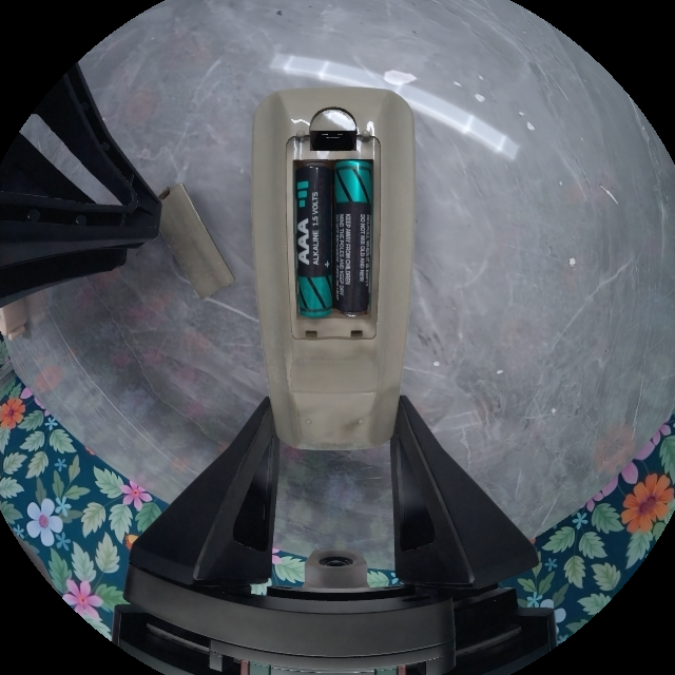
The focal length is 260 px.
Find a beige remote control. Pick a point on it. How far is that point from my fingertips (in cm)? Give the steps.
Where the fingertips would meet: at (335, 408), depth ≈ 10.6 cm
Beige remote control: at (354, 353), depth ≈ 7.7 cm
Ahead = object depth - fingertip depth = 7.7 - 10.6 = -2.9 cm
Right of the fingertips ≈ 0.6 cm
Down from the fingertips ≈ -2.4 cm
Total distance = sqrt(ahead^2 + right^2 + down^2) = sqrt((-2.9)^2 + 0.6^2 + (-2.4)^2) = 3.8 cm
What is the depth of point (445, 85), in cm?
6.7
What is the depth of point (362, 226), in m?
0.065
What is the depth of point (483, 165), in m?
0.082
